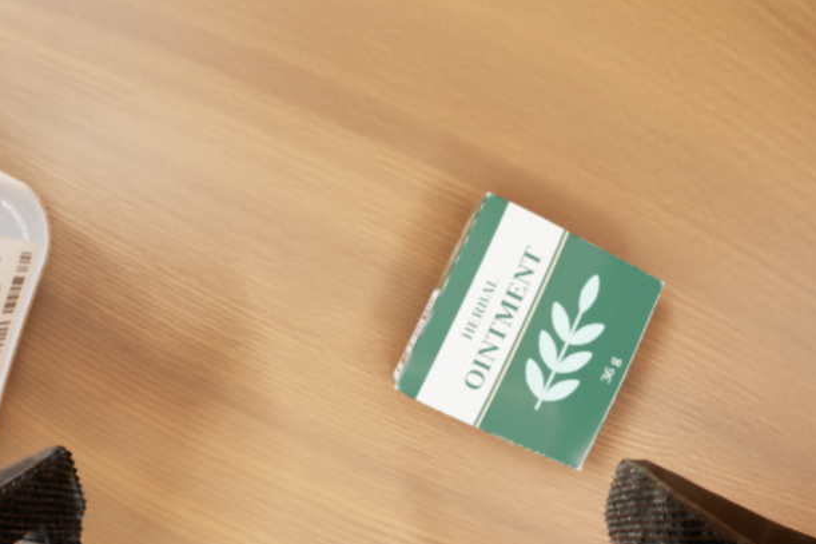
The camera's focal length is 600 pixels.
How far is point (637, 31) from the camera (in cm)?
20.4
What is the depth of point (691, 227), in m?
0.195
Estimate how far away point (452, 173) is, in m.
0.197
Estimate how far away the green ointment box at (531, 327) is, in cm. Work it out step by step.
Real span ≈ 6.3 cm
Opposite edges: (483, 430), (576, 235)
Span in pixels = sqrt((576 - 483)^2 + (430 - 235)^2) = 216 px
Depth = focal length * real span / span in pixels = 600 * 6.3 / 216 = 17.5 cm
